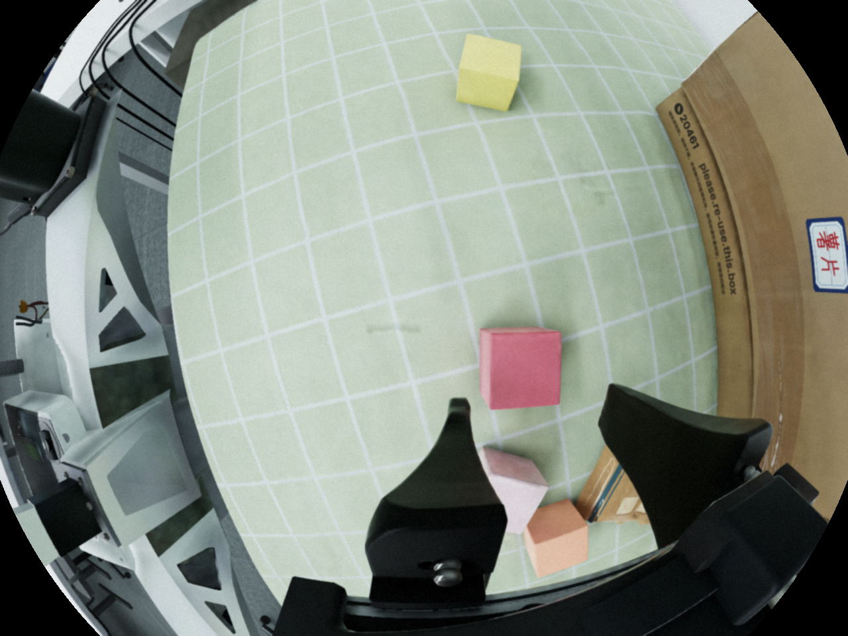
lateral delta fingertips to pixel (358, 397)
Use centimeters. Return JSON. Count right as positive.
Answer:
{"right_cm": -8.3}
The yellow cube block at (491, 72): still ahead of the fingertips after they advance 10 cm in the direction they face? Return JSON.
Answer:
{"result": false}
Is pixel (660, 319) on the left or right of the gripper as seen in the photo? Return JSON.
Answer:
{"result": "right"}
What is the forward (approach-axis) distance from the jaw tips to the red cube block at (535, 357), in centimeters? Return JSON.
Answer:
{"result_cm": 2.5}
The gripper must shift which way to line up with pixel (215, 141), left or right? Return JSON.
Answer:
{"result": "left"}
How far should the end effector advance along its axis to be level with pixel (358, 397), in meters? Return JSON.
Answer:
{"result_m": 0.054}
